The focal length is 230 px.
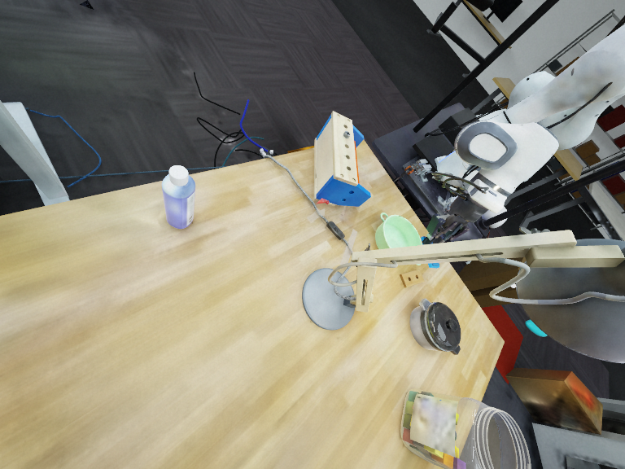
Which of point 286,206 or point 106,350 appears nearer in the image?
point 106,350

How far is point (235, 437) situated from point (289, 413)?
3.89 inches

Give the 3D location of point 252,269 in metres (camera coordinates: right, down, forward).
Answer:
(-0.134, 0.077, 0.520)

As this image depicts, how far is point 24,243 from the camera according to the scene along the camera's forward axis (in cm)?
37.3

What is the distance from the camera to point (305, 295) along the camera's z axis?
1.785 feet

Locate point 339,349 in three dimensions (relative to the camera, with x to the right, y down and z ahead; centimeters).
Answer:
(6.3, 26.5, 53.6)

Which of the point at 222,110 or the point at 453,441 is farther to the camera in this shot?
the point at 222,110

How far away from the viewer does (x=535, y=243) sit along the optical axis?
0.827 feet

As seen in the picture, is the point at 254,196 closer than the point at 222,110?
Yes

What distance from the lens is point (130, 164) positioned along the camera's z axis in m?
1.230

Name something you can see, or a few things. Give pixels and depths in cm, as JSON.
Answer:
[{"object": "black pot lid", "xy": [448, 335], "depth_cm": 60.0}, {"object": "tool box", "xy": [339, 183], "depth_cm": 61.1}, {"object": "purple bottle", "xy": [177, 216], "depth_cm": 43.5}, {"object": "grey pot", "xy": [416, 316], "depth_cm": 64.4}]

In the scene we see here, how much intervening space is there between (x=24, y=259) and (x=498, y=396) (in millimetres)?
2587

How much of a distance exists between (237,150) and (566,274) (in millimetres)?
1638

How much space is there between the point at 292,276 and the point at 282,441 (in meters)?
0.306

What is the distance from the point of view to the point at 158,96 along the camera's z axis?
1467mm

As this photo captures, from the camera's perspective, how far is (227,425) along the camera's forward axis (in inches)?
15.53

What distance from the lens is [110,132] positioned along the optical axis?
124.8 cm

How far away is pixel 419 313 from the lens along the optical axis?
0.638 m
